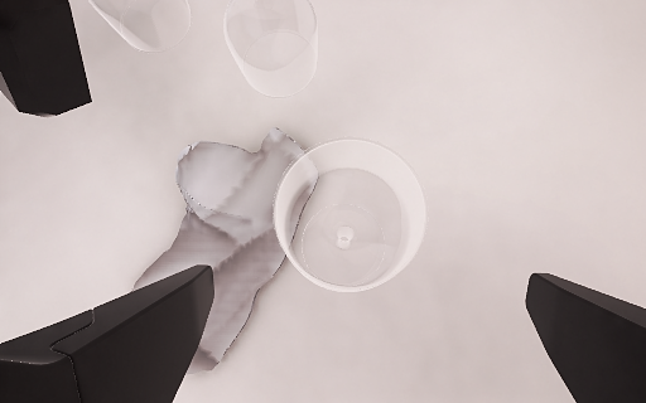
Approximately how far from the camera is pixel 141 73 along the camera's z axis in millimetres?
289

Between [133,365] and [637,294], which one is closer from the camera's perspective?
[133,365]

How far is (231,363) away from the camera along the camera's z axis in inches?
9.70

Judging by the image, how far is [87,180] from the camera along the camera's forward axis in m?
0.27

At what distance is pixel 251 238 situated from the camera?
25.8 centimetres

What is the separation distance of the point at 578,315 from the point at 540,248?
0.19 m

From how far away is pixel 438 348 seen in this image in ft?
0.80

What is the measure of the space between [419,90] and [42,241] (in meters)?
0.28

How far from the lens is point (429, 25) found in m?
0.29

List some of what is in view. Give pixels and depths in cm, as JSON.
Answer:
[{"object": "clear wine glass", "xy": [376, 204], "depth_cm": 19.1}]

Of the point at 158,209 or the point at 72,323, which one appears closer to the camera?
the point at 72,323

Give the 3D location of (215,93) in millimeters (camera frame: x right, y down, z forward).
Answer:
(-78, -78, 284)

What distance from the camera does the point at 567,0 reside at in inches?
11.40

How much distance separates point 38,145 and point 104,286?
0.11 metres

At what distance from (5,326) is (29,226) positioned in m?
0.07

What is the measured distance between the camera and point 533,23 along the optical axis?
0.941 feet

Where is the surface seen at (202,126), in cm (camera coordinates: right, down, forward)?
(-8.5, -5.3, 27.9)
